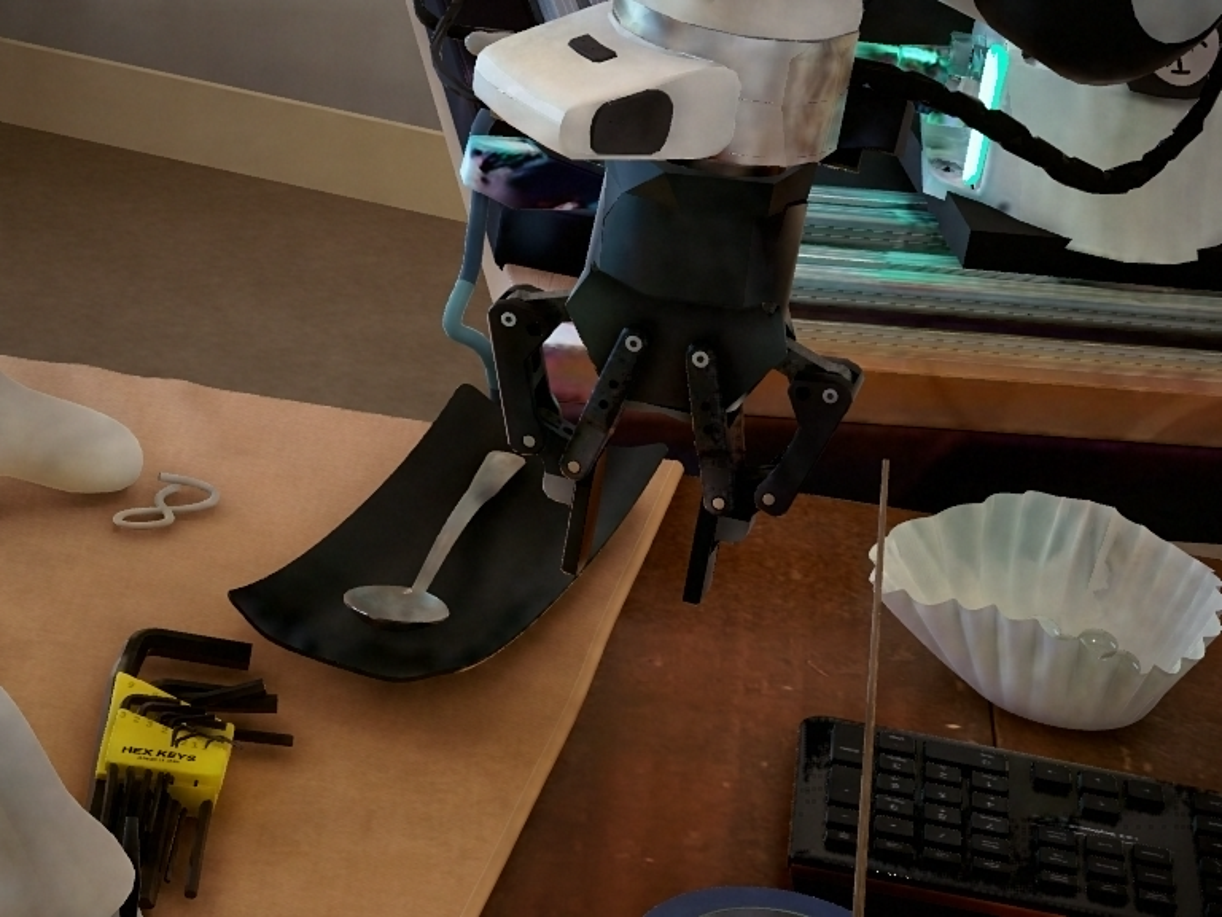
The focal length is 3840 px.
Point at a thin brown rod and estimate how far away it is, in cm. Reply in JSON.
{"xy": [863, 814], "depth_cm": 107.4}
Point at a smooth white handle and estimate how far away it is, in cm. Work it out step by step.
Position in the image: (96, 459)
Edges: (44, 485), (77, 404)
Size in pixels = sqrt((77 - 44)**2 + (485 - 404)**2) = 87 px
True size ~ 3.8 cm
Depth = focal length * true size / size in pixels = 3840 * 3.8 / 87 = 167.7 cm
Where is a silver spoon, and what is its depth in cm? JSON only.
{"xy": [374, 605], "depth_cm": 157.6}
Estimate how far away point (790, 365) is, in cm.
139.6
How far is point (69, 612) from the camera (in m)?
1.575
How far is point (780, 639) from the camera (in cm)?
166.6
